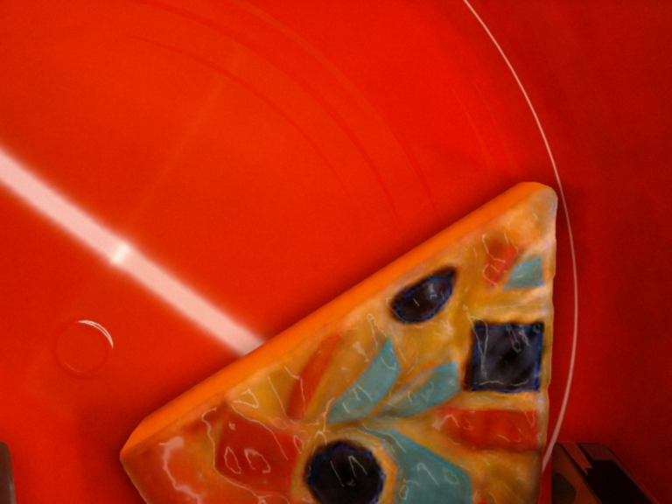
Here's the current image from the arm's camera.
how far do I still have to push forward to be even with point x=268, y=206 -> 0.5 centimetres
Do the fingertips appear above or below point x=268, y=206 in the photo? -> below
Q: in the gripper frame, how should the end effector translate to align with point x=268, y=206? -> left: 0.3 centimetres and up: 3.9 centimetres
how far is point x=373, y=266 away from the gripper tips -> 3.3 centimetres
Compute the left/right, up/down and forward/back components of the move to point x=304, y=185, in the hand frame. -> right: 0.3 centimetres, up: 4.2 centimetres and forward: 0.6 centimetres
